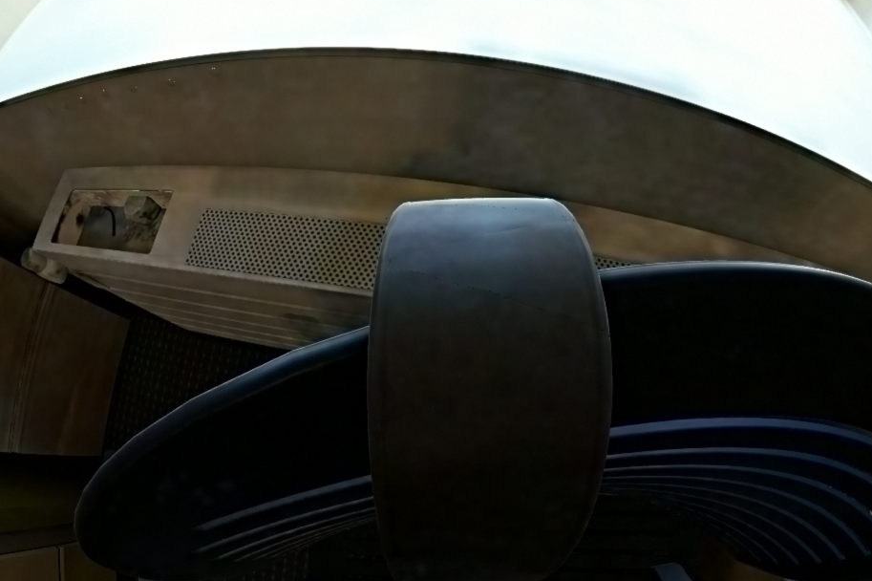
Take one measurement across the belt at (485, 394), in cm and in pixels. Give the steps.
True span ≈ 3.6 cm
Edge pixels: (366, 394), (612, 394)
Span in pixels = 612 - 366 = 246 px
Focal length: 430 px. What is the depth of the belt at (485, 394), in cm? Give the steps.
Distance = focal length × true span / span in pixels = 430 × 3.6 / 246 = 6.3 cm
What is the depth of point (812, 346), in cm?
8.3
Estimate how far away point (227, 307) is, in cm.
49.6
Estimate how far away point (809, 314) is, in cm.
7.7
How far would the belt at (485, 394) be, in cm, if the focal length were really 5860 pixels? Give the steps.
Distance = focal length × true span / span in pixels = 5860 × 3.6 / 246 = 85.8 cm
